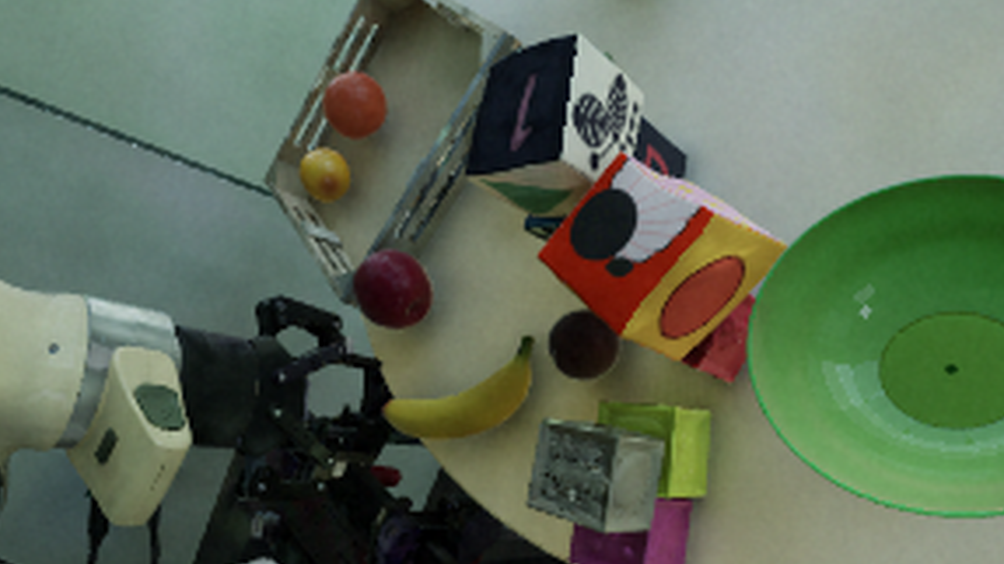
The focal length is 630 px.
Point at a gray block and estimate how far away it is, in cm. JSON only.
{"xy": [589, 460], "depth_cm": 35.9}
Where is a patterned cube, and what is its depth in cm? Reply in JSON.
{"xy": [557, 92], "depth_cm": 35.3}
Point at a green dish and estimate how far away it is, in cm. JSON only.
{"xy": [956, 348], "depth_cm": 33.8}
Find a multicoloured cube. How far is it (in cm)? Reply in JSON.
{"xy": [641, 253], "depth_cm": 32.8}
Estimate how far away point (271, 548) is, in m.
0.776
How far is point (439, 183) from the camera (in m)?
0.617
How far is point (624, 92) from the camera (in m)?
0.387
